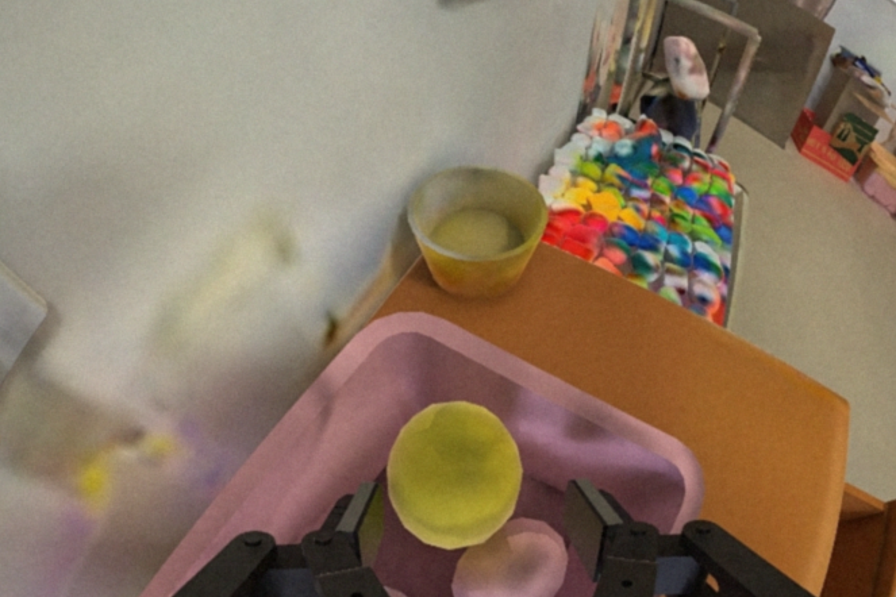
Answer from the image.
open gripper how much for the translucent yellow cup? [centimetres]
Answer:
around 8.9 centimeters
Which lies at a shorter distance from the camera: the yellow-green ovoid at [453, 469] or the translucent yellow cup?
Answer:
the yellow-green ovoid
